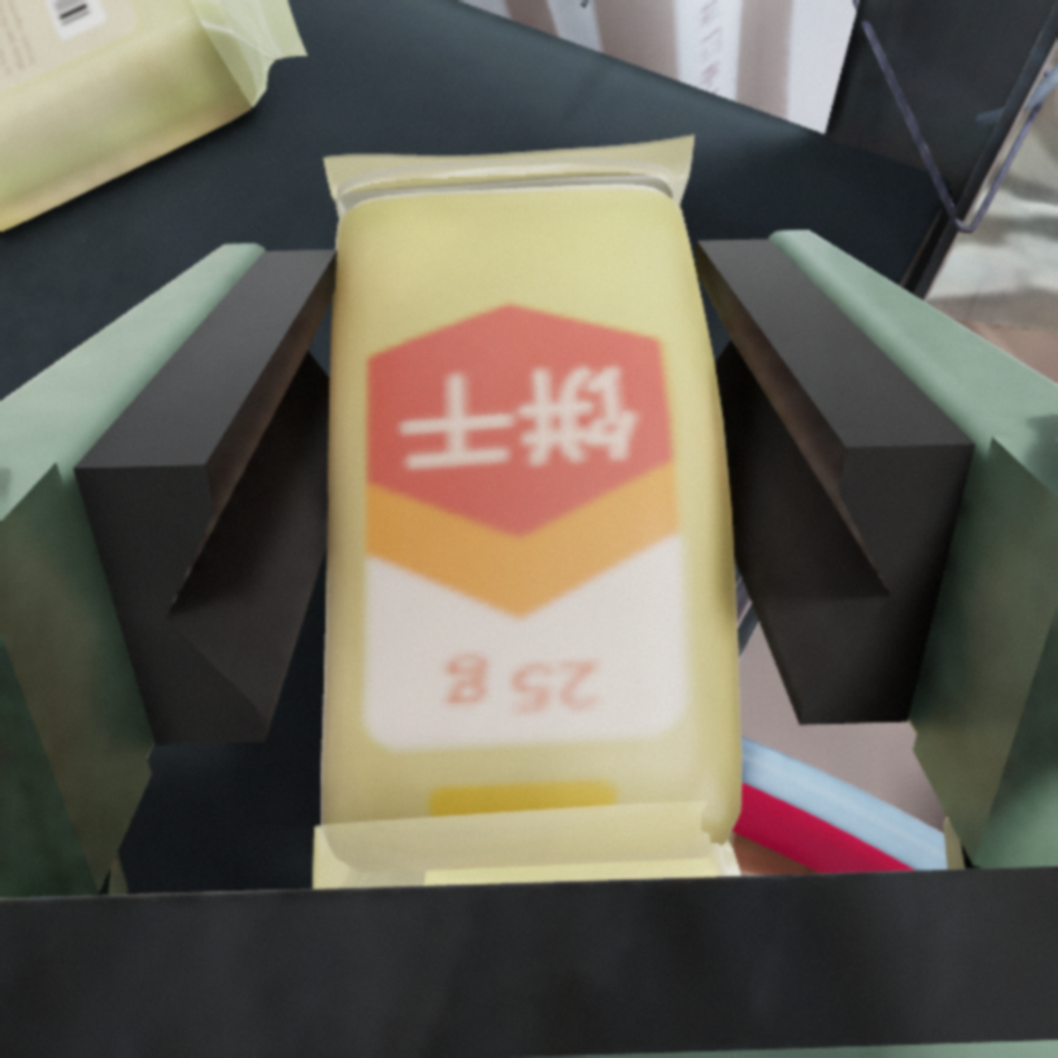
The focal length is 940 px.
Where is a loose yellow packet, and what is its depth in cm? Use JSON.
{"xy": [557, 463], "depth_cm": 8.4}
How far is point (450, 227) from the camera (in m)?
0.094
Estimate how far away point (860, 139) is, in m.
0.164
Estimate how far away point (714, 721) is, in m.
0.076
